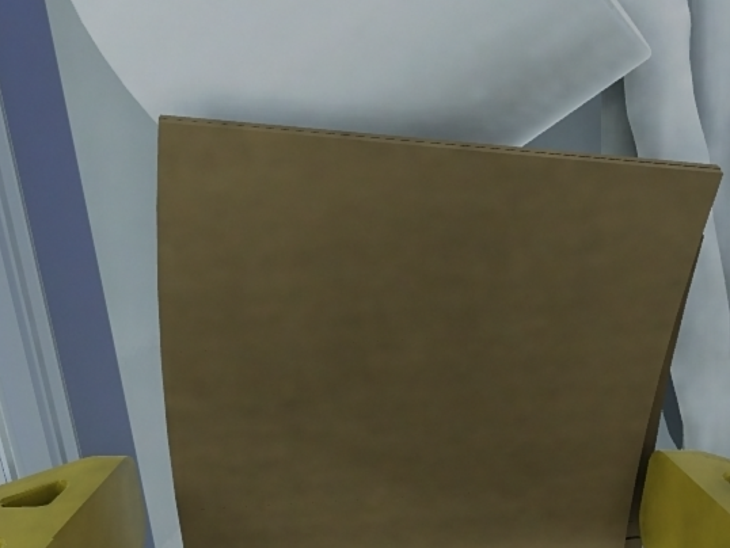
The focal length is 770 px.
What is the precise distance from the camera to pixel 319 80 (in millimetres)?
73

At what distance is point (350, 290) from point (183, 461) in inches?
1.19

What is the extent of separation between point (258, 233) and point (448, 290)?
0.021m

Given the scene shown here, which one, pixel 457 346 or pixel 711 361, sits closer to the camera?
pixel 457 346

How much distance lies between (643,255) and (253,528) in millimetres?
57

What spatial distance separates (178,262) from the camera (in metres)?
0.079

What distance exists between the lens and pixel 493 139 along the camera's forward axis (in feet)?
0.277

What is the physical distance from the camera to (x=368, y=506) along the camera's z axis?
0.322ft

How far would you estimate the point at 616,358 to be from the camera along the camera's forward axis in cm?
8.8

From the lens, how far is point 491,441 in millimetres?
94

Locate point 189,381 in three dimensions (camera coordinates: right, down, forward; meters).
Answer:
(-0.020, 0.012, 0.087)

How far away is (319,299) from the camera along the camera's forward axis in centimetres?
8.2

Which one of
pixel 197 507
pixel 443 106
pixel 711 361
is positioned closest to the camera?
pixel 443 106

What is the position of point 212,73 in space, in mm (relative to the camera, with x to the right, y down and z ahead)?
(-15, -20, 74)

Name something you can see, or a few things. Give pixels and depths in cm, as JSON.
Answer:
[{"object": "brown cup sleeve", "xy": [316, 398], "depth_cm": 8.9}]

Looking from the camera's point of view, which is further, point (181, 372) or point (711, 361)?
point (711, 361)

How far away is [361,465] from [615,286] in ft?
0.120

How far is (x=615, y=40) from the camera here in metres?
0.075
